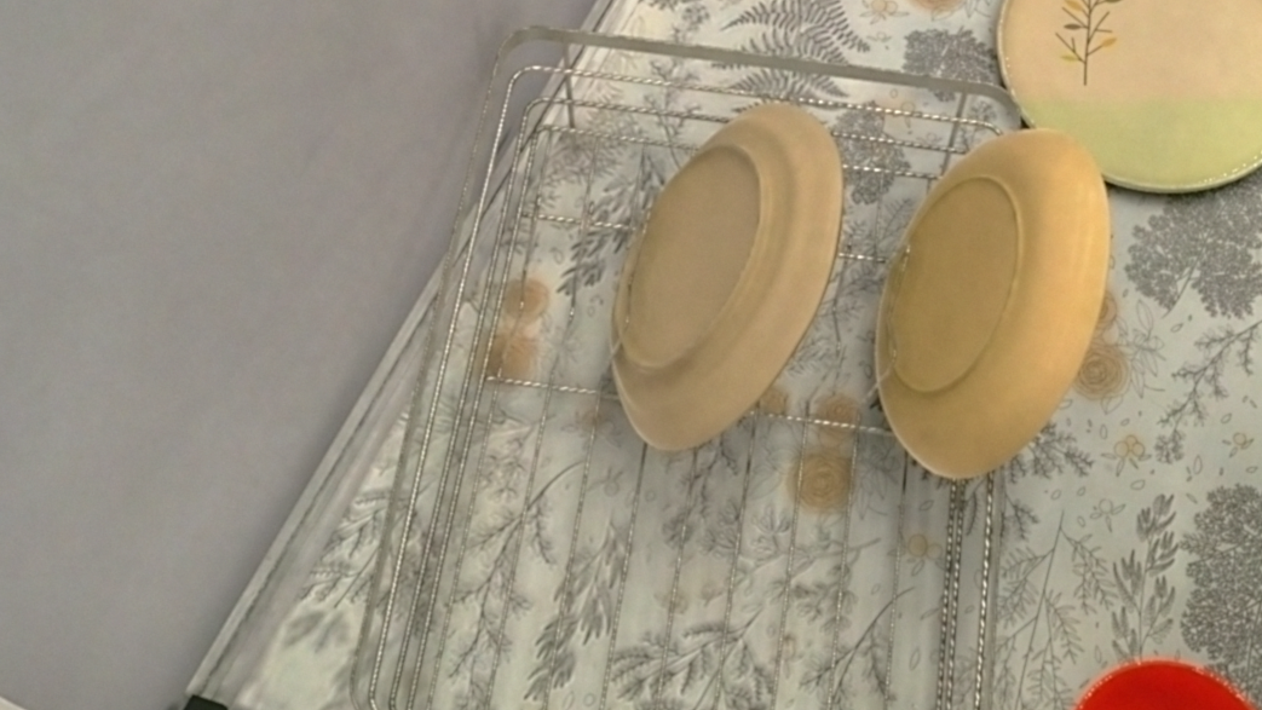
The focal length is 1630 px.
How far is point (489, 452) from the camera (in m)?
0.95
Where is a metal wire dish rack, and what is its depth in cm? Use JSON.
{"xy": [745, 58], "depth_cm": 95.8}
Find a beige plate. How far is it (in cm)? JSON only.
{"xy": [1122, 58], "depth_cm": 109.0}
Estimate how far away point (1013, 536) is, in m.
0.94
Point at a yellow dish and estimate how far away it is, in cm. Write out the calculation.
Position in the image: (971, 381)
Opposite edges: (973, 476), (1021, 130)
Size in pixels = √((1021 − 973)² + (476 − 130)²) = 349 px
Real size ≈ 18.8 cm
Distance = focal length × real size ÷ size in pixels = 1630 × 18.8 ÷ 349 = 87.8 cm
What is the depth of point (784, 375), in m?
0.98
